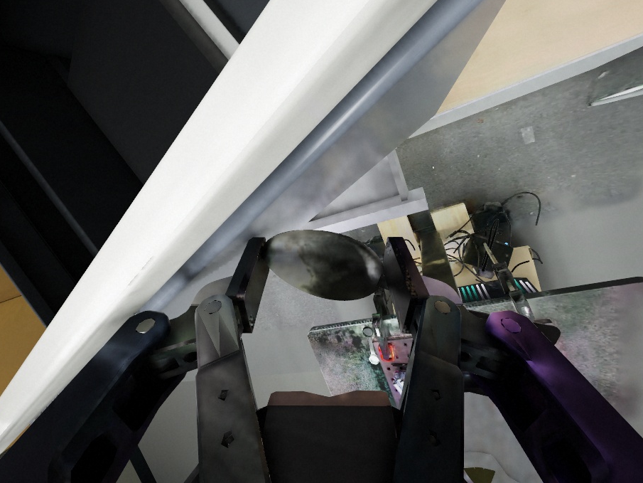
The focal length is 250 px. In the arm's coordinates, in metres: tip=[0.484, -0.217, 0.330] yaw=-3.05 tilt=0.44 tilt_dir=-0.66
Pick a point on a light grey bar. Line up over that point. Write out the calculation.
Light grey bar: at (218, 34)
Spot straight below the gripper: (390, 175)
Gap right in the picture ≈ -0.185 m
Gap up in the picture ≈ 0.180 m
Picture right, in the arm's axes = (cos(yaw), sin(yaw)) = (cos(-3.05), sin(-3.05)) = (-0.996, -0.091)
Picture up, in the arm's axes = (-sin(yaw), cos(yaw)) = (0.091, -0.996)
Move = gap right × picture right + gap up × picture up = -0.185 × (-0.996, -0.091) + 0.180 × (0.091, -0.996) = (0.201, -0.162) m
Goal = tip + move = (0.484, -0.217) + (0.201, -0.162) = (0.685, -0.379) m
Distance to move = √(0.201² + (-0.162)²) = 0.258 m
Already lined up (within 0.02 m)? 0.258 ≥ 0.02, so no
